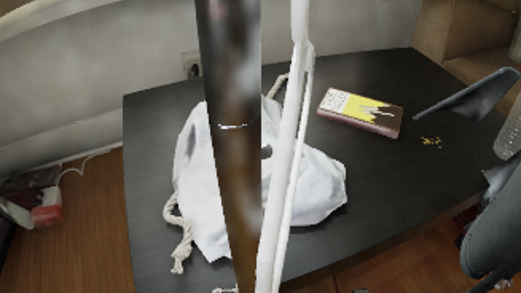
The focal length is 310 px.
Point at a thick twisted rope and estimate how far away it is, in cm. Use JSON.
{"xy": [177, 220], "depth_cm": 42.4}
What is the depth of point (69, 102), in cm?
104.1
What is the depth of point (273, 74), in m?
0.755
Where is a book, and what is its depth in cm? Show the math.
Location: (348, 109)
Opposite edges: (322, 100), (401, 124)
Size in the image = sqrt((401 - 322)^2 + (124 - 100)^2) = 83 px
Real size ≈ 17.2 cm
Distance = focal length * real size / size in the image = 310 * 17.2 / 83 = 64.2 cm
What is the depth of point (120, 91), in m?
1.117
